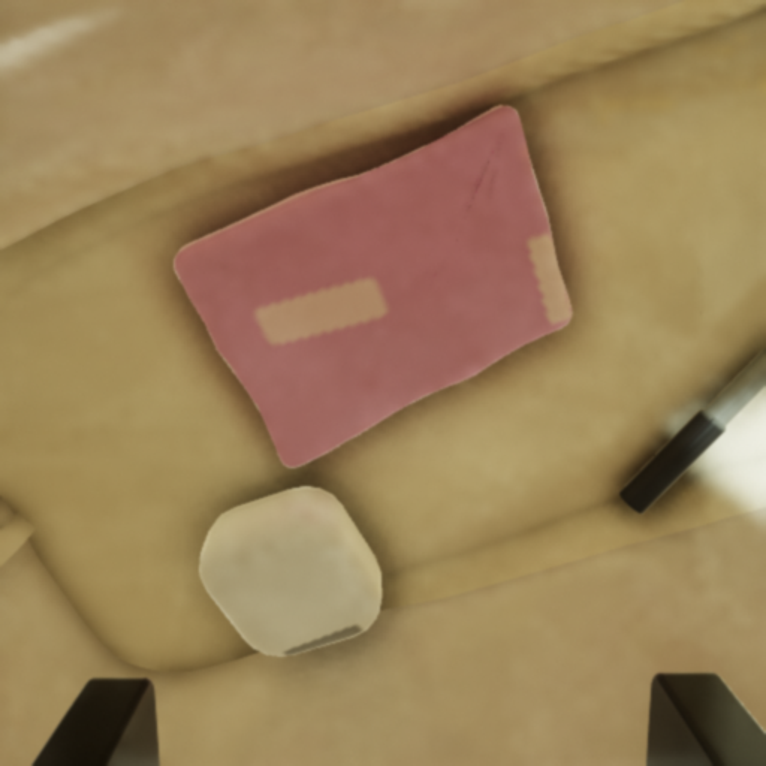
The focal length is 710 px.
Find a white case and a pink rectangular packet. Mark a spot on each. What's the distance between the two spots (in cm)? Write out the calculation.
White case: at (313, 572), depth ≈ 17.2 cm
Pink rectangular packet: at (295, 285), depth ≈ 15.5 cm
Offset in the image plane ≈ 6.8 cm
Depth offset = 17.2 - 15.5 = 1.7 cm
Straight-line distance = √(offset in the image plane² + depth offset²) = √(6.8² + 1.7²) = 7.0 cm
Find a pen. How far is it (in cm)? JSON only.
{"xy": [657, 478], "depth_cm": 17.9}
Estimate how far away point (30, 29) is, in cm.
7.3
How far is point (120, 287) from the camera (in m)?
0.17
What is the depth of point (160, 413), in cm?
17.8
